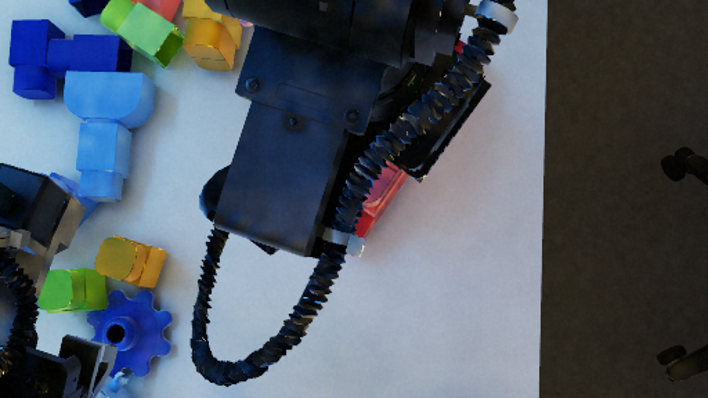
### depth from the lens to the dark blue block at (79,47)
57.4cm

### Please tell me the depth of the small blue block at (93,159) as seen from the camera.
55.9cm

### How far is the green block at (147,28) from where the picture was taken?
57.4cm

